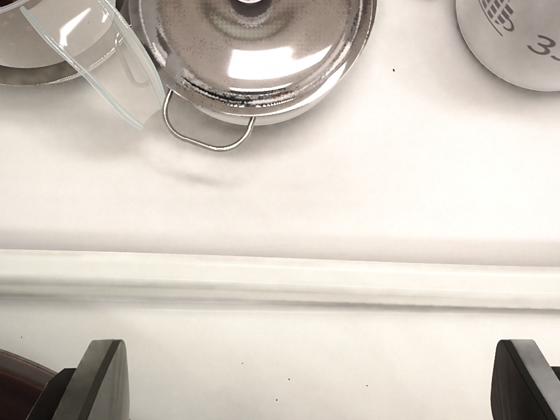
Let me know the depth of pixel (166, 57). Give it in metres. Reply in plain English. It's about 0.291 m away.
i need the depth for pixel (15, 208)
Give it in metres. Reply in plain English. 0.332 m or so.
If I'm looking through this camera, how far away is the round metal container @ (248, 128)? Give it in metres. Reply in plain English. About 0.296 m.
Need depth of pixel (233, 200) from the camera. Give it in metres. Reply in plain English. Roughly 0.333 m.
How far off is pixel (182, 286) from whoever took this picture? Give it in metres. Reply in plain English. It's about 0.297 m away.
